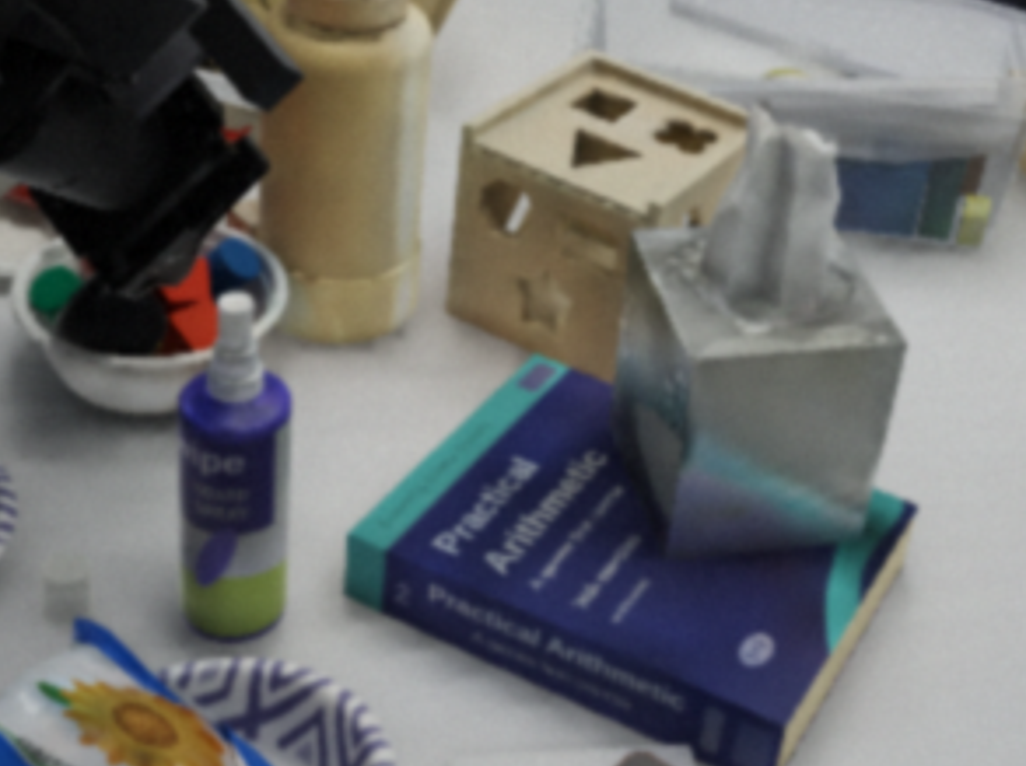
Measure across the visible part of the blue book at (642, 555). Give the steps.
Physical size ≈ 24.4 cm
Edges: (427, 455), (851, 653)
Size in the image = √((851 − 427)² + (653 − 455)²) = 468 px
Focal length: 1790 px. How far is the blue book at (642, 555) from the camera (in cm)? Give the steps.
Depth = focal length × physical size ÷ size in the image = 1790 × 24.4 ÷ 468 = 93.3 cm
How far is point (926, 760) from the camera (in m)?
0.868
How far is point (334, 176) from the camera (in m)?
1.031
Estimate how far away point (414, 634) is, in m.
0.897
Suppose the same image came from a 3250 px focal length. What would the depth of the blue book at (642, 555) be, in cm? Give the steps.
Depth = focal length × physical size ÷ size in the image = 3250 × 24.4 ÷ 468 = 169.4 cm
